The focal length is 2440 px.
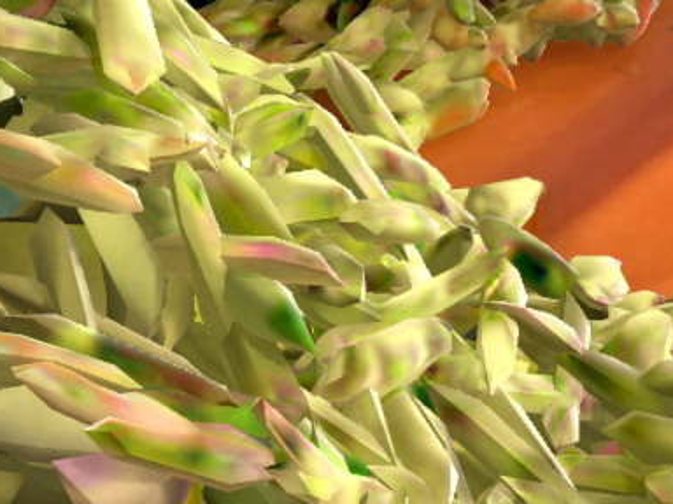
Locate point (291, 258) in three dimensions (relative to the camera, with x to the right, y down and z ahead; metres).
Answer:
(-0.007, 0.001, 0.378)

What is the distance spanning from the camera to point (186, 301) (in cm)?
38.3

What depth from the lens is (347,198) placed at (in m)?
0.433

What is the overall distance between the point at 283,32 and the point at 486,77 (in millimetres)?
62

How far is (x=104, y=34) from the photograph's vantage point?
38.4cm

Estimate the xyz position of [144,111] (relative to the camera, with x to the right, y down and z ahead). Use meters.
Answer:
(-0.031, -0.022, 0.388)

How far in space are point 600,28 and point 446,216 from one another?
15.4 cm

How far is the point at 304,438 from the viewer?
0.348 meters

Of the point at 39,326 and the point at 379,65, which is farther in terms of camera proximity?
the point at 379,65

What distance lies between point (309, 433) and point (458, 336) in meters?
0.068

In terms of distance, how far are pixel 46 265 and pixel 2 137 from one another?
2.1 cm

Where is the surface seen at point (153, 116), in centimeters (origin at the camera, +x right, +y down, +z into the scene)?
(-2.9, -2.1, 38.5)

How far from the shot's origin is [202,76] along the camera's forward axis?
39.8 cm

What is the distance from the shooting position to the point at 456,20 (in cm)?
67.1

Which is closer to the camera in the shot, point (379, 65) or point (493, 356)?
point (493, 356)

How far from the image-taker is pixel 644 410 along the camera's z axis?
424 mm

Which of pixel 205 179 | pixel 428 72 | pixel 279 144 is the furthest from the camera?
pixel 428 72

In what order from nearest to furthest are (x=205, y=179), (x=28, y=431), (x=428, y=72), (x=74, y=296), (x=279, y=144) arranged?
(x=28, y=431), (x=74, y=296), (x=205, y=179), (x=279, y=144), (x=428, y=72)

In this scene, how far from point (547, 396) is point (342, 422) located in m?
0.056

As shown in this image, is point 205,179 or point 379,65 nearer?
point 205,179

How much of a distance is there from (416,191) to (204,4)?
185 millimetres

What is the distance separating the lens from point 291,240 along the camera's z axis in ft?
1.294

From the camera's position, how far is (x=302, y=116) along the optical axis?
1.454 ft
